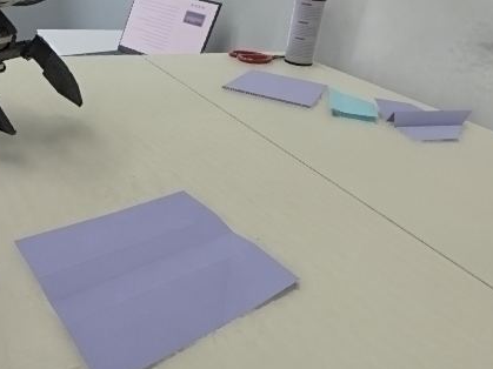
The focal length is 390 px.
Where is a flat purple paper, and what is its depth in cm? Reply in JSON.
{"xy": [271, 85], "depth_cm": 66.3}
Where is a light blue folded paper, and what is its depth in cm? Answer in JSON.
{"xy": [353, 108], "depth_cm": 59.5}
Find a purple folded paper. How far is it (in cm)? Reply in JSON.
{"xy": [404, 118], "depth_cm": 56.9}
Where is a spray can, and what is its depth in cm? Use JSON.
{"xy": [307, 21], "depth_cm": 76.8}
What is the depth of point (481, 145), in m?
0.55
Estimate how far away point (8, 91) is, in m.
0.52
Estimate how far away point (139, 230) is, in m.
0.30
